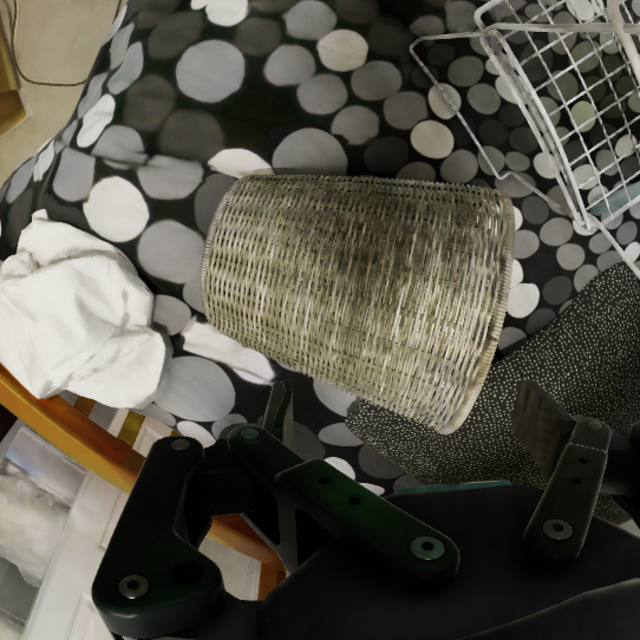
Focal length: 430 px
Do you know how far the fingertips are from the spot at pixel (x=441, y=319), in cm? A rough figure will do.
I'd put it at 18cm.
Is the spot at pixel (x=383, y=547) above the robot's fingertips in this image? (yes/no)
No.
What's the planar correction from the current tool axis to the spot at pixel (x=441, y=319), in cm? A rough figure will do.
Move 6cm to the right and 2cm down.
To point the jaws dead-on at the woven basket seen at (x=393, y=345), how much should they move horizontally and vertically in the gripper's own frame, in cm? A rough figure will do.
It's 2cm to the right and 4cm down.
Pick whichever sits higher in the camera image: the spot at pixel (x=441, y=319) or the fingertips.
In the camera image, the spot at pixel (x=441, y=319) appears higher than the fingertips.
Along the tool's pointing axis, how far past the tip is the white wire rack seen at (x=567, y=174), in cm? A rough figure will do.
Close to 21cm.
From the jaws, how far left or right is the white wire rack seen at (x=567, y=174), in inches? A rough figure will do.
Approximately 8in to the right.
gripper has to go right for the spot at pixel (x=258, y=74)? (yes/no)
no
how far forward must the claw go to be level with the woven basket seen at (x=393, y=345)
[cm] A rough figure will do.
18cm.
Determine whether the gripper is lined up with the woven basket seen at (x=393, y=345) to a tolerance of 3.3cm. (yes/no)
no
